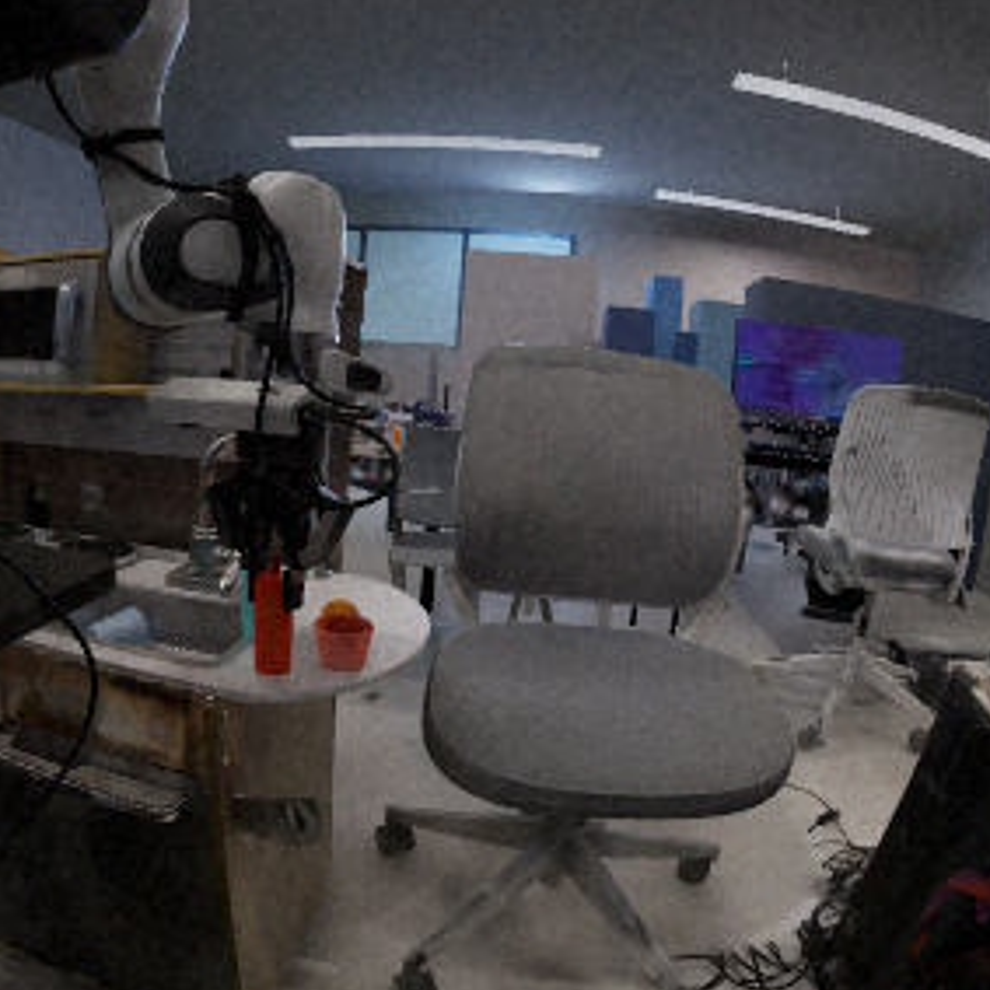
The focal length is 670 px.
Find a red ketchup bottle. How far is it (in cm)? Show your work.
Location: (271, 592)
Endpoints: (274, 556), (274, 674)
Size in the image = 674 - 556 = 118 px
Actual size ≈ 10.2 cm
Distance from the camera = focal length × actual size / size in the image = 670 × 10.2 / 118 = 57.9 cm
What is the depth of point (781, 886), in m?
0.955
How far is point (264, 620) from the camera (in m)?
0.545
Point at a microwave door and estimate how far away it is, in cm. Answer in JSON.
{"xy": [50, 306], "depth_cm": 77.7}
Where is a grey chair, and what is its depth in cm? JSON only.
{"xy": [543, 512], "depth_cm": 101.3}
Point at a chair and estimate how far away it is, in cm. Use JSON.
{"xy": [907, 477], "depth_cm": 141.6}
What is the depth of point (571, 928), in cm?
90.3
